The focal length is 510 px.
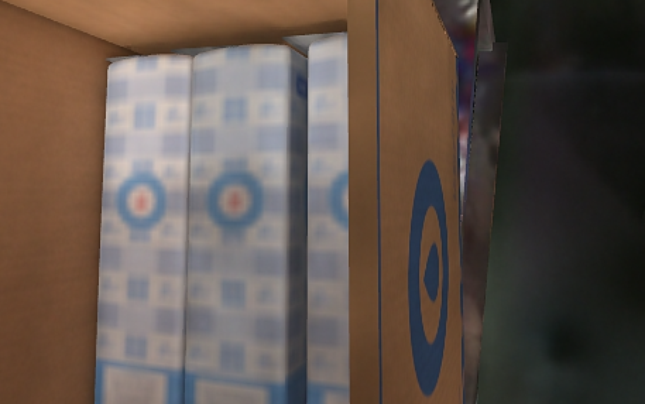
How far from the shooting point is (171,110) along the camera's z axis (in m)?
0.414

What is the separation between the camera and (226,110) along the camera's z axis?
39.5 centimetres

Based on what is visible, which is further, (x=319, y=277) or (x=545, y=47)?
(x=545, y=47)

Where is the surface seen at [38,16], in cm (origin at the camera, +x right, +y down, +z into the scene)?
(-20.9, -13.9, 38.3)

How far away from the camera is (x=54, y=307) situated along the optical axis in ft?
1.325

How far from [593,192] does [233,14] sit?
2.458ft

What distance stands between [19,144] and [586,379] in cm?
91.3

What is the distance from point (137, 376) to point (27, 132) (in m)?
0.205

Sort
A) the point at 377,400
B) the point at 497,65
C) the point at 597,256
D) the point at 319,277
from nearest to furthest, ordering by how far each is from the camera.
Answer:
the point at 377,400 < the point at 319,277 < the point at 497,65 < the point at 597,256

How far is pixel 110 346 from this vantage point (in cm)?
43.6

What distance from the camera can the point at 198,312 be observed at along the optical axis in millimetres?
405

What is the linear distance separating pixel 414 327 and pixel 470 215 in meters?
0.553

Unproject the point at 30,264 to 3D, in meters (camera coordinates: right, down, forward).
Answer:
(-0.208, 0.043, 0.384)

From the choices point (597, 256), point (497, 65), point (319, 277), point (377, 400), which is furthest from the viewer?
point (597, 256)

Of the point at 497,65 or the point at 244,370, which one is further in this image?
the point at 497,65

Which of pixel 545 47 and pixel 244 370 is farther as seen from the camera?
pixel 545 47

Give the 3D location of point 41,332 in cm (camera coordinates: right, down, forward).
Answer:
(-20.3, 9.4, 39.5)

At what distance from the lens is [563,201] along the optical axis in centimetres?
89.0

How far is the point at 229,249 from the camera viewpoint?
15.52 inches

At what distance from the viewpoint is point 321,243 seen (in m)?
0.366

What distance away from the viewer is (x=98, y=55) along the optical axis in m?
0.435

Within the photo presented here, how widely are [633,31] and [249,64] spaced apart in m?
0.783

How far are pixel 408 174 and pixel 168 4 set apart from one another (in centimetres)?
21.8
